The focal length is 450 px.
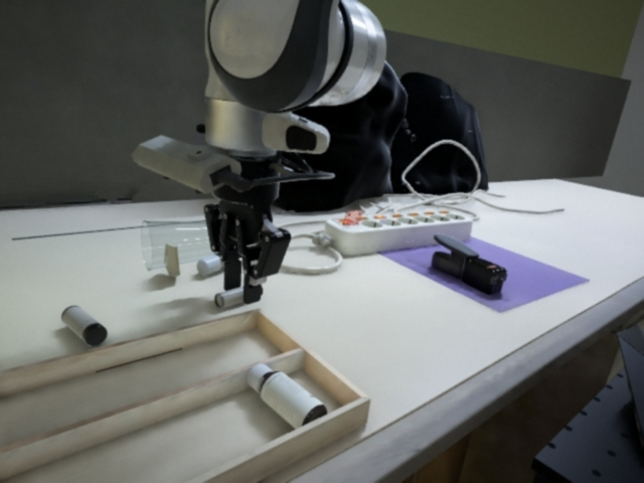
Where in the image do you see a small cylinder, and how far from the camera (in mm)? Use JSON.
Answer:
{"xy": [227, 299], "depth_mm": 538}

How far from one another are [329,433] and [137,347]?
19.6 centimetres

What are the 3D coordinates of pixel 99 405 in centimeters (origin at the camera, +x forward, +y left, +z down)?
(36.6, 17.9, 13.1)

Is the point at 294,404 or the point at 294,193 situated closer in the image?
the point at 294,404

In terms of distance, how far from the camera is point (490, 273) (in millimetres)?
648

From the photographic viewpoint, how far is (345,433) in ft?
1.20

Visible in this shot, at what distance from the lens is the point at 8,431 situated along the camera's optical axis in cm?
33.1

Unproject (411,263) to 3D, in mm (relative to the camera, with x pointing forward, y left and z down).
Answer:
(749, -147, 36)

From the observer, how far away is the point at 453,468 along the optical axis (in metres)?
1.11

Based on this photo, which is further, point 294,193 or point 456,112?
point 456,112

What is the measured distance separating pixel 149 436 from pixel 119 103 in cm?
69.0

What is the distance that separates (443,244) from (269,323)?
347mm

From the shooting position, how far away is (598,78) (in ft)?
5.75

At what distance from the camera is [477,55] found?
1336 millimetres

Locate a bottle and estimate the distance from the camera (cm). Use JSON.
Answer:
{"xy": [295, 409], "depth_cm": 34.9}

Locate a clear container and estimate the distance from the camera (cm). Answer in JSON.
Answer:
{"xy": [162, 235], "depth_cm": 59.5}

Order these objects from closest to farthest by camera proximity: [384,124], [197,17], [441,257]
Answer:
[441,257] → [197,17] → [384,124]

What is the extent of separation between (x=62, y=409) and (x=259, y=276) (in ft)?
0.71

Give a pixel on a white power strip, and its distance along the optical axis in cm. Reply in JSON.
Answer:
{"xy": [355, 237], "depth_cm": 75.0}

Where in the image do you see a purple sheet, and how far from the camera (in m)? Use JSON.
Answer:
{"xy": [519, 289], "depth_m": 0.689}

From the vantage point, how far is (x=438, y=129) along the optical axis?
125.8 centimetres

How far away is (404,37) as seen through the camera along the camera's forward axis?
1.16m
